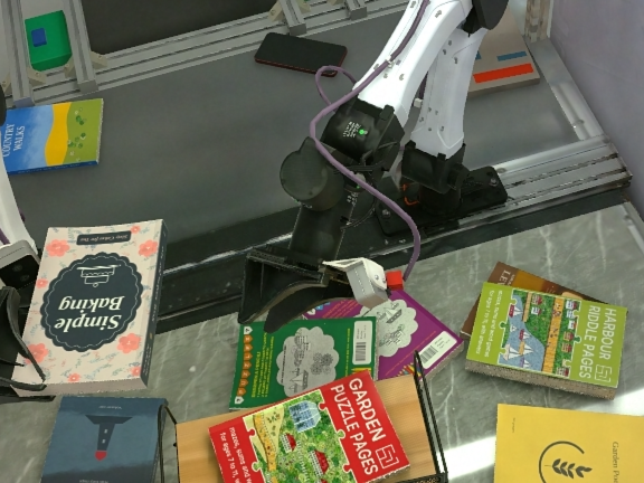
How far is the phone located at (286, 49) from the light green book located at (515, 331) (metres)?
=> 0.70 m
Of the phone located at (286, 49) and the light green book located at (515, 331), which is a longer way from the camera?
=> the phone
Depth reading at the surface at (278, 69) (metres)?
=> 1.68 m
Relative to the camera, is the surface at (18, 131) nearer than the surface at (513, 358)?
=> no
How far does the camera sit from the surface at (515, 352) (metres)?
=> 1.28 m
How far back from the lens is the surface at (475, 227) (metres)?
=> 1.47 m
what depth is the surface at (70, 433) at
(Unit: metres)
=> 1.30 m
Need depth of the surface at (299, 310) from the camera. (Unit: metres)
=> 1.14 m
